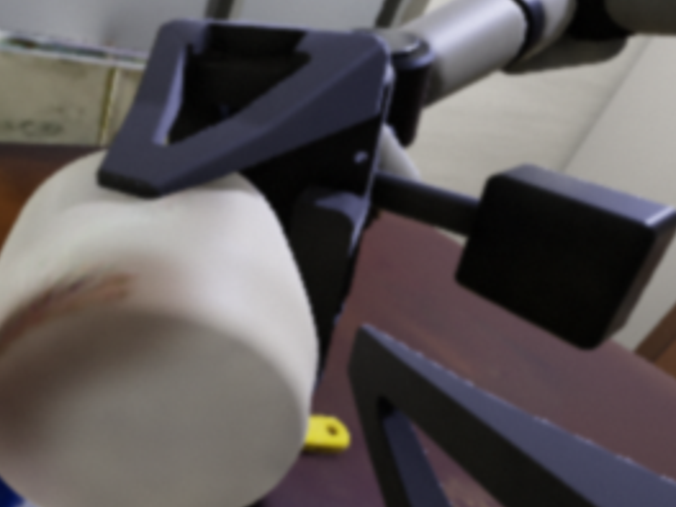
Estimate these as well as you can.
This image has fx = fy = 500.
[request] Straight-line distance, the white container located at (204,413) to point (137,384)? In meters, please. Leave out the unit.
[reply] 0.014
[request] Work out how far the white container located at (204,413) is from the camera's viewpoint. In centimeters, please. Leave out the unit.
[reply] 8.9
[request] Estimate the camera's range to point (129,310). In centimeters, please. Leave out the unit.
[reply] 7.4
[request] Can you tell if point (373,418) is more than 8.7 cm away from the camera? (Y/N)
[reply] Y
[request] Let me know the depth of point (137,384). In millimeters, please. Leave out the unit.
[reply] 81
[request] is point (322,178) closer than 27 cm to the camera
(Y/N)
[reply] Y
